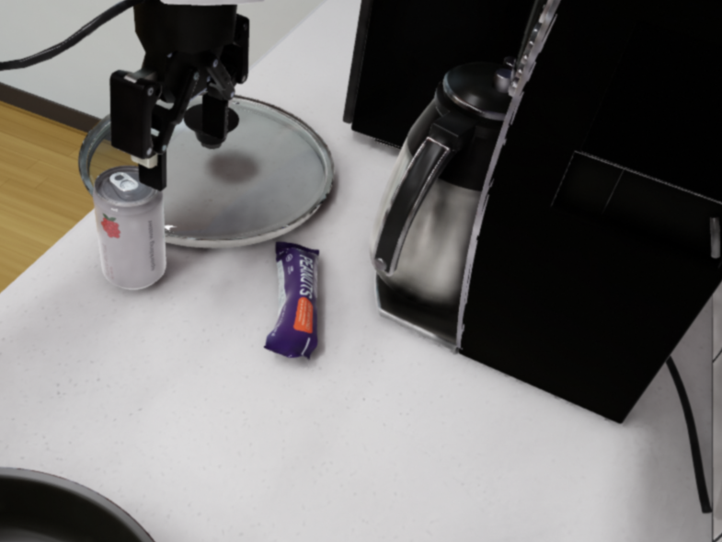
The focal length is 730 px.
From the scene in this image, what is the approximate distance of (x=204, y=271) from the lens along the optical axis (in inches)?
27.57

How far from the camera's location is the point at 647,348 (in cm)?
57.7

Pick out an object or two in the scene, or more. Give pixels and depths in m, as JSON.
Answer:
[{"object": "soda can", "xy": [122, 212], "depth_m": 0.599}, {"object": "purple snack bar", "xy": [297, 285], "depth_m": 0.669}]

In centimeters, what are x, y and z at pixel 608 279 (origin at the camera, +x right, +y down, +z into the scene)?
(18.8, 0.6, 55.4)

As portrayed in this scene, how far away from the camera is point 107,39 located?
2.005 meters

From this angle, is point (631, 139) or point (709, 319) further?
point (709, 319)

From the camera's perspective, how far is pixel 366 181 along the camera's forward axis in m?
0.843

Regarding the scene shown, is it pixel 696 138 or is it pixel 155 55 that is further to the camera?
pixel 155 55

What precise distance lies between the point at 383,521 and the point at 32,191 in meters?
1.790

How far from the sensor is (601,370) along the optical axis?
61.0 cm

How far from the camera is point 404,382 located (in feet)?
2.101

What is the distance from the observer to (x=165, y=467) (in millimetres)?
547

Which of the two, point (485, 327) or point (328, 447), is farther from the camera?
point (485, 327)

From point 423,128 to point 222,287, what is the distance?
239mm

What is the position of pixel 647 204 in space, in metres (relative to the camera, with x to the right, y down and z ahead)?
(0.204, -0.047, 0.520)

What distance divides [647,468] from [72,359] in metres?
0.491

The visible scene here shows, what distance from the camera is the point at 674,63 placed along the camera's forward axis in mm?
441

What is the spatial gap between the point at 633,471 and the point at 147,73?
0.494 meters
